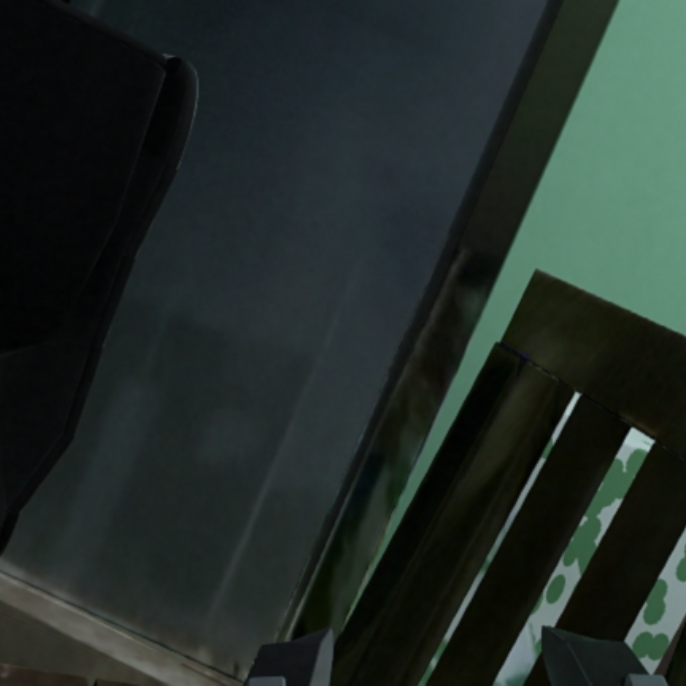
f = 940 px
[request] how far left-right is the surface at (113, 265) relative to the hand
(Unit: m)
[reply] left: 0.11 m
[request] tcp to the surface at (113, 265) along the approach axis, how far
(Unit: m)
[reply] 0.09 m
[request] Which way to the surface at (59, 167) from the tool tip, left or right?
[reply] left
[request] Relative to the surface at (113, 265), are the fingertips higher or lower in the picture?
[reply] lower
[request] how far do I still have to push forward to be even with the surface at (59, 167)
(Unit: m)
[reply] 0.07 m
